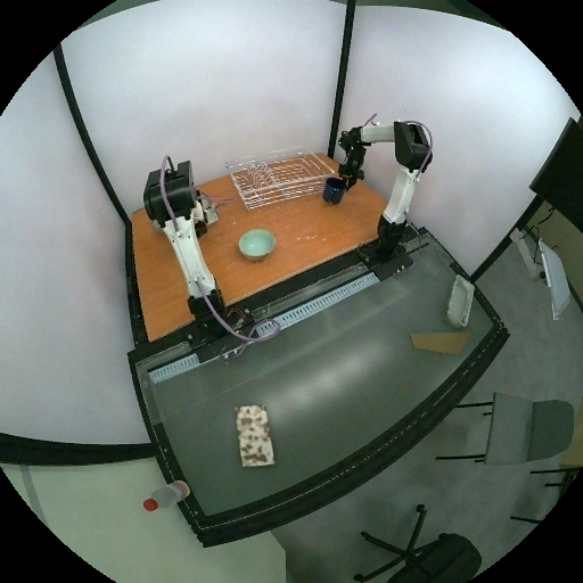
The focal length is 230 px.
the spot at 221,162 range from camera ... 100.1 centimeters
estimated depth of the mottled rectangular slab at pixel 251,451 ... 45.9 centimeters
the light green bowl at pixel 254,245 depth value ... 78.0 centimeters
